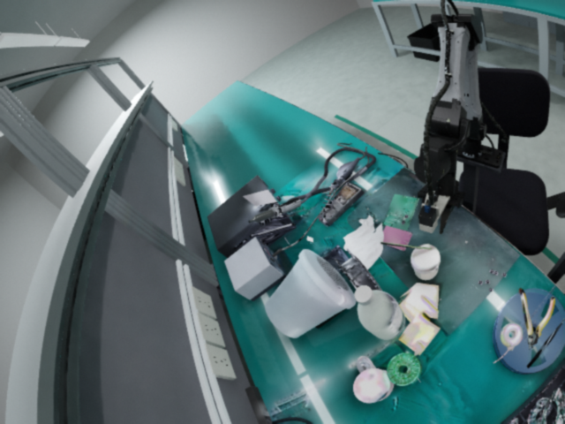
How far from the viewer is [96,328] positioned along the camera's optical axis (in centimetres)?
33.1

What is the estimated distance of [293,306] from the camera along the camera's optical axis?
53.2 cm

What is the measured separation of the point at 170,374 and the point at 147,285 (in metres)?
0.218

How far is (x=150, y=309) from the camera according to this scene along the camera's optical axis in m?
0.493

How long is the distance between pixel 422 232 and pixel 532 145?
1.687 meters

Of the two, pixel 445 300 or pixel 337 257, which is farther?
pixel 337 257

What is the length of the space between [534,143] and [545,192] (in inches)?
39.32

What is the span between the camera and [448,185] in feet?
1.545

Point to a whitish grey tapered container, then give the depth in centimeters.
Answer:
(295, 316), 53.2 centimeters

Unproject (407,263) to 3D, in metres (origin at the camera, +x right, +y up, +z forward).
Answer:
(0.303, -0.125, 0.585)

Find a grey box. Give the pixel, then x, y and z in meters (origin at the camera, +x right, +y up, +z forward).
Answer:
(251, 274), at (-0.084, -0.166, 0.690)

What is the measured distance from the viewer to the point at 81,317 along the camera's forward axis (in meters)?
0.268

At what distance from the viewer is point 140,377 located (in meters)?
0.338

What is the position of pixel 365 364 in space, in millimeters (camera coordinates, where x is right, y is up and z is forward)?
(167, -304, 450)

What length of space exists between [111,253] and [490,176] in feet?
4.539

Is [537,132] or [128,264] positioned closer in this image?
[128,264]

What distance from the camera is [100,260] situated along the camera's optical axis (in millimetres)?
446

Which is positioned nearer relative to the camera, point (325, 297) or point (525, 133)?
point (325, 297)

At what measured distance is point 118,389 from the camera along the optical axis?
281 mm
